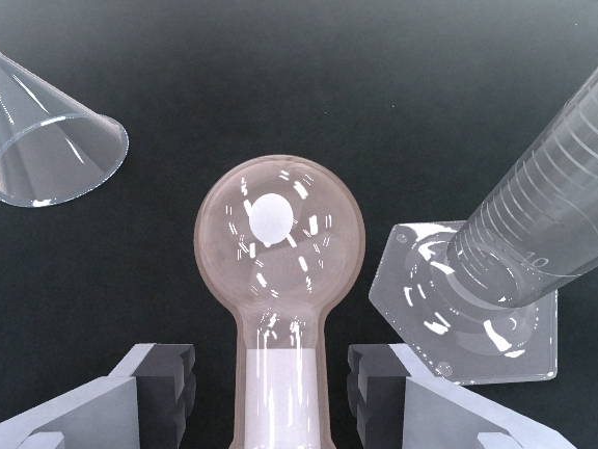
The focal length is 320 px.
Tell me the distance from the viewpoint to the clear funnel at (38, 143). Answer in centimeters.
12.1 centimetres.

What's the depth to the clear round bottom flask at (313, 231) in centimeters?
7.4 centimetres.

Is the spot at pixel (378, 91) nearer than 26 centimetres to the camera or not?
Yes.

